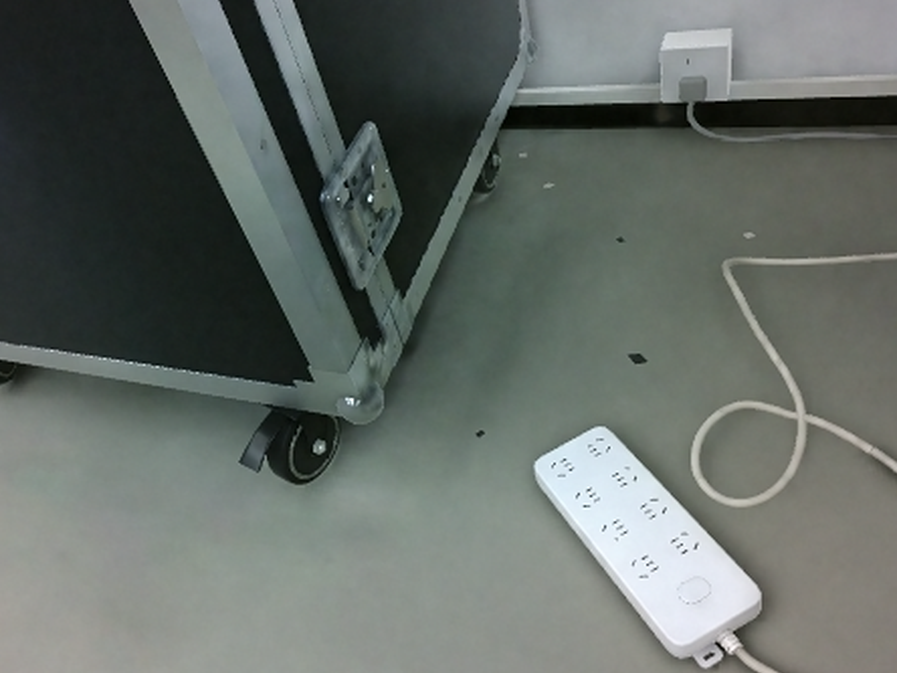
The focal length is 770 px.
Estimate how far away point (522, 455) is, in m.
0.848
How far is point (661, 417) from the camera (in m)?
0.832
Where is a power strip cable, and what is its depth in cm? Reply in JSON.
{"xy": [752, 322], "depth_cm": 83.3}
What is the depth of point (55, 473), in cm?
103.8
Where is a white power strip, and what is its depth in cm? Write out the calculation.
Position in the image: (708, 605)
Edges: (612, 579), (686, 509)
Size in the image = √((686 − 612)² + (579 − 509)²) = 102 px
Physical size ≈ 9.5 cm
Distance from the camera = focal length × physical size / size in the image = 770 × 9.5 / 102 = 71.7 cm
